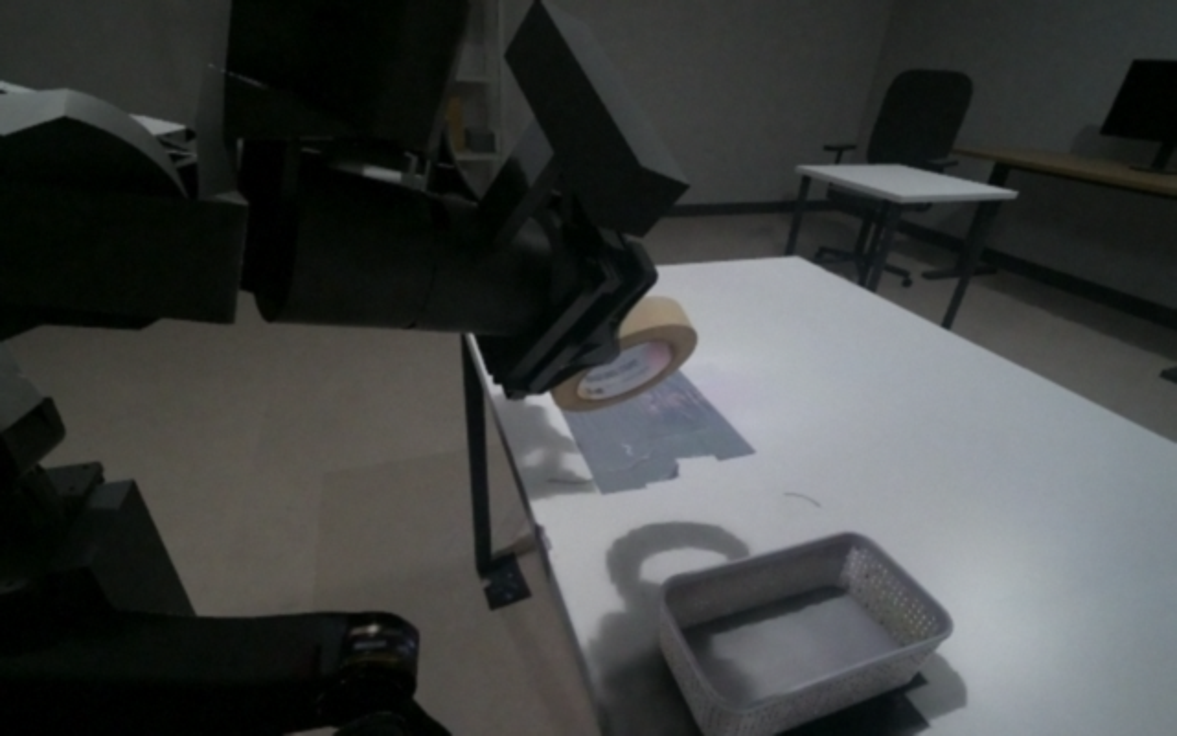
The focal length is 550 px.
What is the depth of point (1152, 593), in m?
0.467
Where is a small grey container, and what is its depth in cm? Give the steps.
Location: (732, 637)
Edge pixels: (669, 669), (936, 599)
Size in pixels = sqrt((936 - 669)**2 + (669 - 599)**2) = 276 px
Actual size ~ 19.1 cm
Depth = focal length * actual size / size in pixels = 550 * 19.1 / 276 = 38.1 cm
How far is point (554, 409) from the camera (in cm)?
66.1
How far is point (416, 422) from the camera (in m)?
1.898
